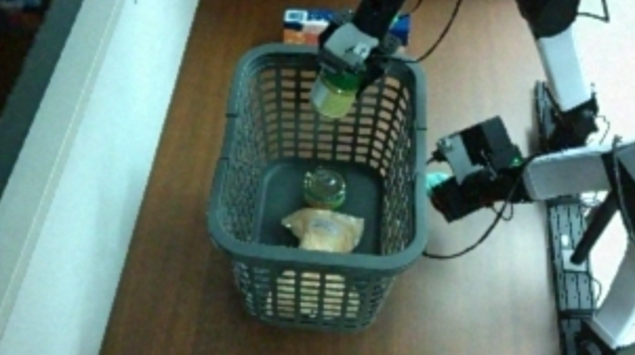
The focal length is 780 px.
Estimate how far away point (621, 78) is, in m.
2.66
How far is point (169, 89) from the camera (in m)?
1.60
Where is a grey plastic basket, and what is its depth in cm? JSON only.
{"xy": [366, 276], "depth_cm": 103.7}
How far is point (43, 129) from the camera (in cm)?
104.3
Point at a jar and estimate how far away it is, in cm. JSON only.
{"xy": [326, 101], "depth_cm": 119.6}
